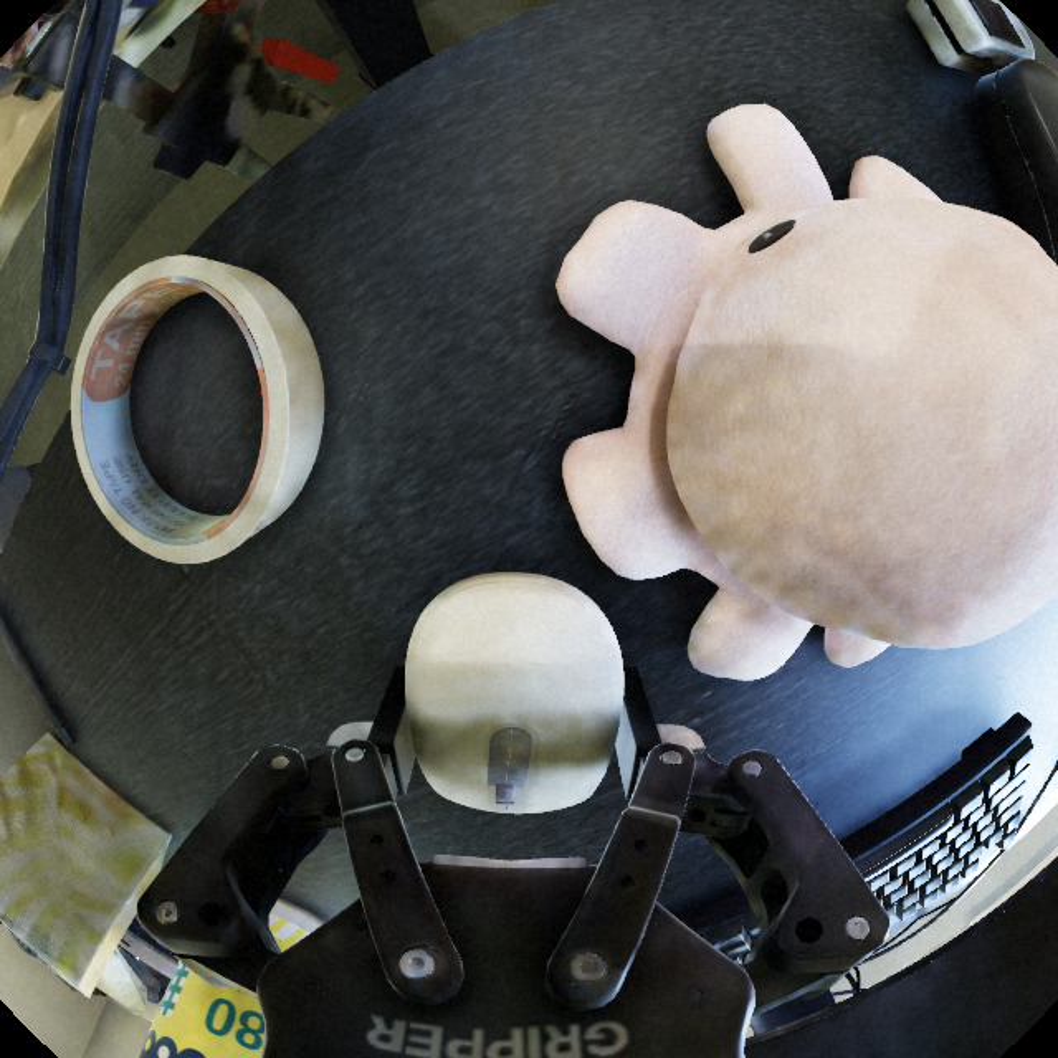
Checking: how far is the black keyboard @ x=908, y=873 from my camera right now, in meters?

0.183 meters

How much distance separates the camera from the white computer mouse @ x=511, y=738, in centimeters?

11.6 centimeters

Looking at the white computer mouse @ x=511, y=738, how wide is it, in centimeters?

5.7 centimeters

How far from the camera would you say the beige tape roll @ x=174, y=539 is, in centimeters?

12.3 centimeters

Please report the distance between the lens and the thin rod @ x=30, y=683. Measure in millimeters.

170 millimeters

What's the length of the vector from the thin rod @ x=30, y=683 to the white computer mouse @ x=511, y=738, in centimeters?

29.8 centimeters

